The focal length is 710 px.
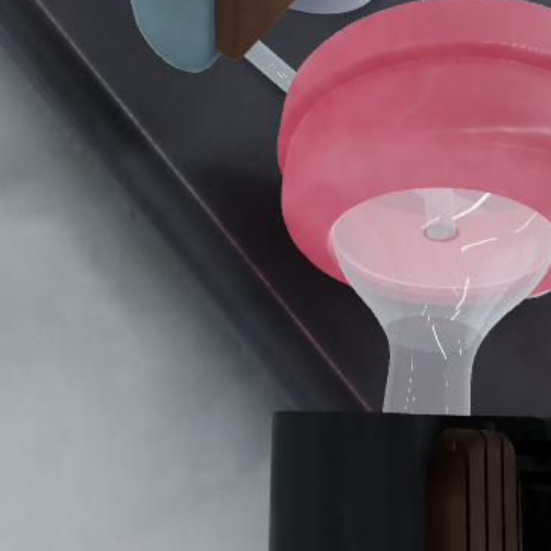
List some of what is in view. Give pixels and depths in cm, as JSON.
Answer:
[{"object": "pink collar ring", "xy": [522, 131], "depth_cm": 9.7}]

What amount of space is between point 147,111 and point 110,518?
0.079 meters

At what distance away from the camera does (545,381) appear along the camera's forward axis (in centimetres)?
15.3

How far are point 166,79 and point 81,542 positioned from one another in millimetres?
93

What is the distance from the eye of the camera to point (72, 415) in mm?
114

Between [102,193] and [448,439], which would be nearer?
[448,439]

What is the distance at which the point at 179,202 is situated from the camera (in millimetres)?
117

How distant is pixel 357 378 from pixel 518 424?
0.220 ft

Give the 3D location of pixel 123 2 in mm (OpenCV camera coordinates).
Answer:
(-32, -57, 155)

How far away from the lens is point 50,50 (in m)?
0.121

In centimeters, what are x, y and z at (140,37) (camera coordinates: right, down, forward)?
(-2.8, -4.9, 15.2)

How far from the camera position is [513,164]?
9.8 centimetres

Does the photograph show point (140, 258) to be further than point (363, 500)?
Yes

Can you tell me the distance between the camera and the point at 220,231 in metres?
0.118

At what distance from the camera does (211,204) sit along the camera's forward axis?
0.139 meters

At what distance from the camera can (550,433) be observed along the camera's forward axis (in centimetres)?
6.5
